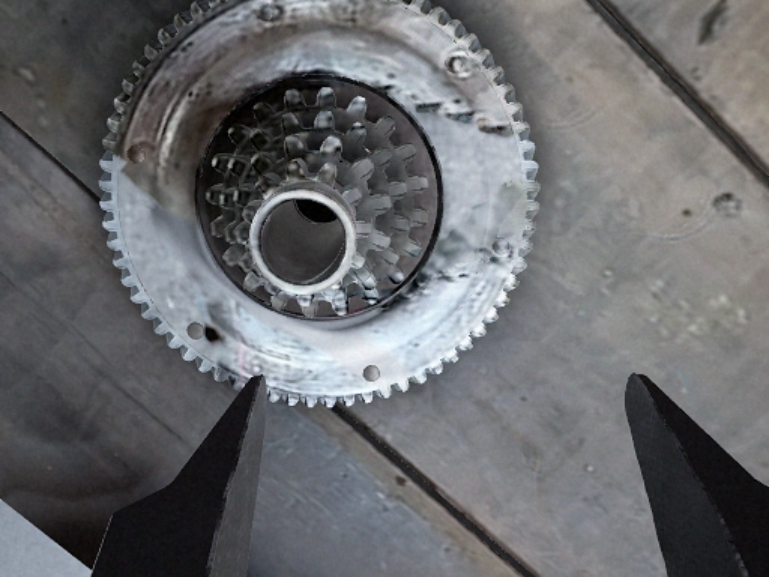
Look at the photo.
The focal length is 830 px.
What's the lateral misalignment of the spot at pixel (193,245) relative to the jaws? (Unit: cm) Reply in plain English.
Seen from the wrist camera, the spot at pixel (193,245) is offset from the fingertips by 6.2 centimeters to the left.

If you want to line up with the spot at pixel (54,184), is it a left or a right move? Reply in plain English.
Relative to my fingers, the spot at pixel (54,184) is on my left.

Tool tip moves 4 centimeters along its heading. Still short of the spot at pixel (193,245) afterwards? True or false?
true

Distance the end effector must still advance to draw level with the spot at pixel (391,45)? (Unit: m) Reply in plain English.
In the gripper's forward direction, the gap from the tips to the spot at pixel (391,45) measures 0.118 meters.

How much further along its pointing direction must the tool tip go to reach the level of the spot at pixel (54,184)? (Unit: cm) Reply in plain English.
The approach-axis offset between the TCP and the spot at pixel (54,184) is 11.8 centimeters.

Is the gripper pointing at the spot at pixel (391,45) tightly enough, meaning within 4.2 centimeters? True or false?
true

